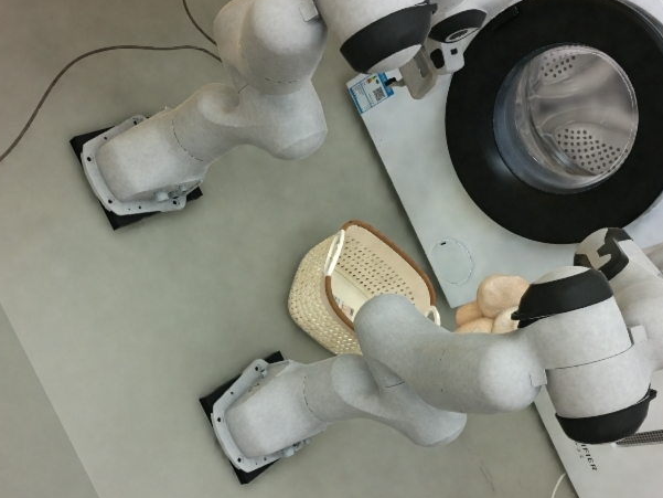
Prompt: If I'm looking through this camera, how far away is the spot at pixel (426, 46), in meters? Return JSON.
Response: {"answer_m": 1.37}

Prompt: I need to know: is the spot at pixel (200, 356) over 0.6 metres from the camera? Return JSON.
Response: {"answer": true}

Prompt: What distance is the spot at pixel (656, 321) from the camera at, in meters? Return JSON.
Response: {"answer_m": 0.95}

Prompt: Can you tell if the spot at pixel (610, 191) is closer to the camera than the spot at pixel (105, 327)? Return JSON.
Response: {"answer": false}

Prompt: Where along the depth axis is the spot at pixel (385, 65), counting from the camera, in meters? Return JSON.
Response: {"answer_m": 0.89}

